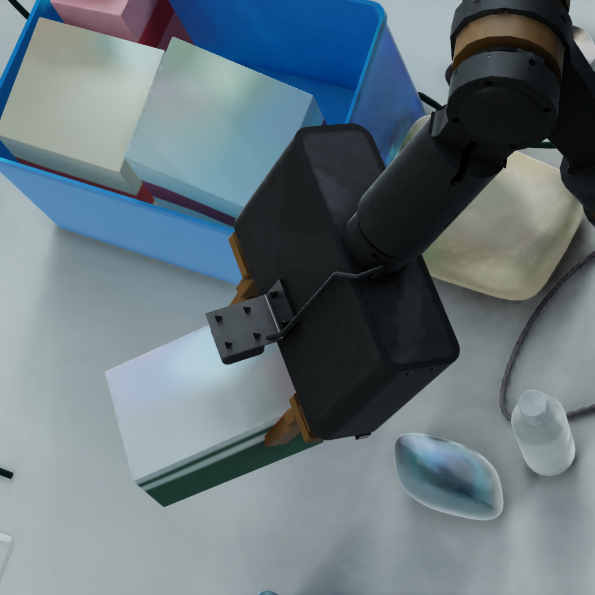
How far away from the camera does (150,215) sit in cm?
125.9

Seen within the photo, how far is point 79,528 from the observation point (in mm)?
1330

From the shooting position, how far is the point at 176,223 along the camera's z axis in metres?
1.252

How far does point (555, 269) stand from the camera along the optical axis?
51.99 inches

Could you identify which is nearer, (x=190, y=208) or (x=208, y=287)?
(x=190, y=208)

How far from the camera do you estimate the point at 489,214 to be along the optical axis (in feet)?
4.163

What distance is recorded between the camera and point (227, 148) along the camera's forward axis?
3.963ft

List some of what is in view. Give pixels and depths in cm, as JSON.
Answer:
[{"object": "dark cable", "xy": [513, 358], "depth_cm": 130.2}]

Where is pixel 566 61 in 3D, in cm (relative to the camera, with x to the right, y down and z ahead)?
(12.6, -11.0, 91.8)

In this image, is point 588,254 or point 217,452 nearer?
point 217,452

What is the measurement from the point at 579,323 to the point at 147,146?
316 mm

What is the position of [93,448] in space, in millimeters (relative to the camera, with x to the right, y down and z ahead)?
(-140, 104, 1348)

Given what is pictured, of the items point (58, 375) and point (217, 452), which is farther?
point (58, 375)

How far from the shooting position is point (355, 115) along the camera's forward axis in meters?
1.228

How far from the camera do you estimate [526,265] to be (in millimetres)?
1261

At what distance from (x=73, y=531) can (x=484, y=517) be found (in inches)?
11.26

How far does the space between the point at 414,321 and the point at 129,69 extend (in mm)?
346

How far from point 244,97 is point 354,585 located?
0.326m
